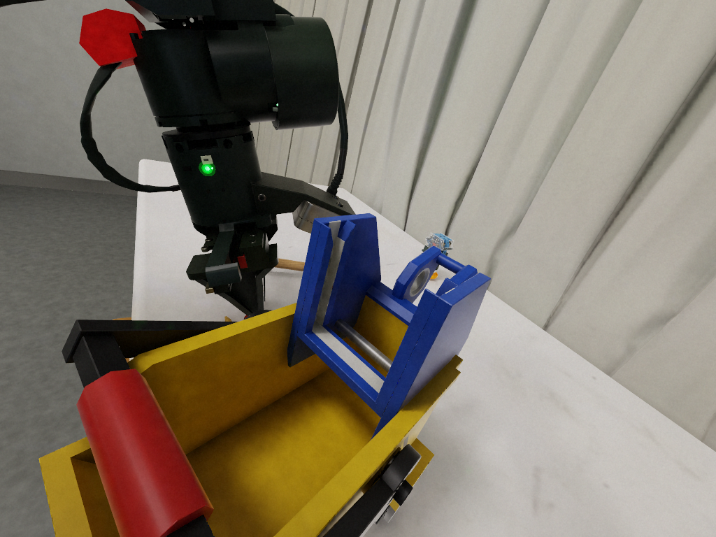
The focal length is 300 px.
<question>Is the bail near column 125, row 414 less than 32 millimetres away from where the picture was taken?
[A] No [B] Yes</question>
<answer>A</answer>
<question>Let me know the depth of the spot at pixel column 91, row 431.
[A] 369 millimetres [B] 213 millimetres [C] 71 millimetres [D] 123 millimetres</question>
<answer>C</answer>
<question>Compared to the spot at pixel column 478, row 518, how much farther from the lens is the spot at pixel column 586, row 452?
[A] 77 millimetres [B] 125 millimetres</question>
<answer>A</answer>
